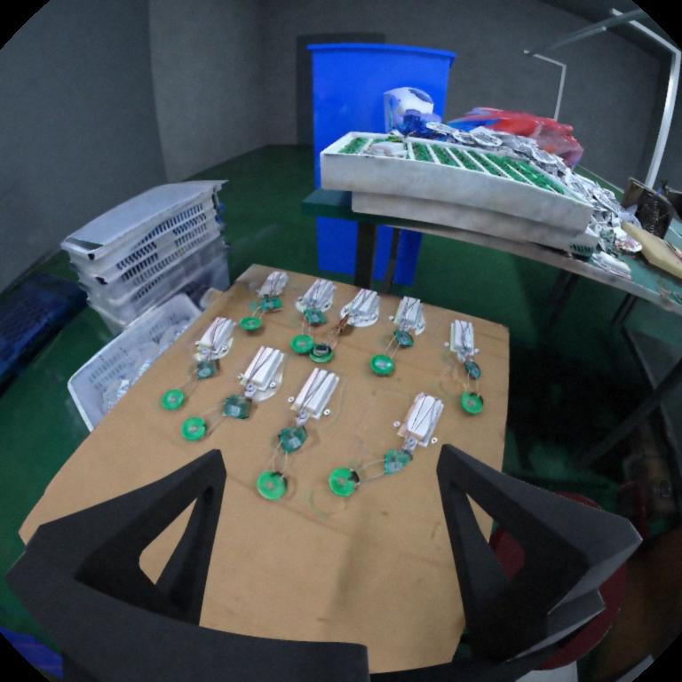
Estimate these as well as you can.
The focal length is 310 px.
Question: how much farther is the white plastic crate at column 143, row 240 compared to the spot at pixel column 474, row 124
Use a full sentence.
Answer: How much farther the white plastic crate at column 143, row 240 is than the spot at pixel column 474, row 124 from the camera: 13 cm.

Question: how far behind the spot at pixel column 48, row 503, depth-wise, is the spot at pixel column 295, row 252? Use a full sentence.
Answer: From the viewpoint, the spot at pixel column 295, row 252 is farther than the spot at pixel column 48, row 503 by approximately 157 cm.

Question: Determine whether the spot at pixel column 392, row 621 is located at a distance greater than 8 cm from the camera. Return a boolean.
Answer: True

Question: If I'm looking through this camera, how far away is the spot at pixel column 57, row 469? Use a full sentence.
Answer: The depth of the spot at pixel column 57, row 469 is 74 cm.

